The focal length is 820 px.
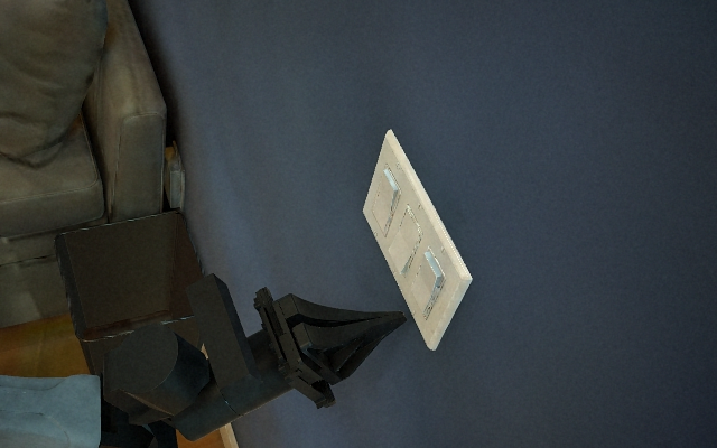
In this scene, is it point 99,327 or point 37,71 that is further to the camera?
point 99,327

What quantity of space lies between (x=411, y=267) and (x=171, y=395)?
230 mm

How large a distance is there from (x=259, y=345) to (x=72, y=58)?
3.387 feet

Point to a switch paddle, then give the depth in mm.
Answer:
(387, 180), 715 mm

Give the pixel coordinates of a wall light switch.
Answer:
[453, 278]

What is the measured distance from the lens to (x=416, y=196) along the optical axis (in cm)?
67.8

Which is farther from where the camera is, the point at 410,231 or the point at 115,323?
the point at 115,323

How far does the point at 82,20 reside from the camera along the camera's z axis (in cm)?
147.7

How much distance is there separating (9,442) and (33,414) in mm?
30

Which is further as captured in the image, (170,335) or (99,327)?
(99,327)

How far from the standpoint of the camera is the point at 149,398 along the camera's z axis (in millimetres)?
613

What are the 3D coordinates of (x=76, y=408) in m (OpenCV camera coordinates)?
(-0.227, 0.148, 0.656)

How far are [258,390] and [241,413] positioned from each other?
3.0cm

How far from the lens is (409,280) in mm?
723

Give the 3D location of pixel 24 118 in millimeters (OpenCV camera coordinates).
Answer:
(-625, -198, 1526)

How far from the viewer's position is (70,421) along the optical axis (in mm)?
646

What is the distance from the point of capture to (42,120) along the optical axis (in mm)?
1550

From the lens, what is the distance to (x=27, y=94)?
4.957 ft

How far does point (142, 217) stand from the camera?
5.538 feet
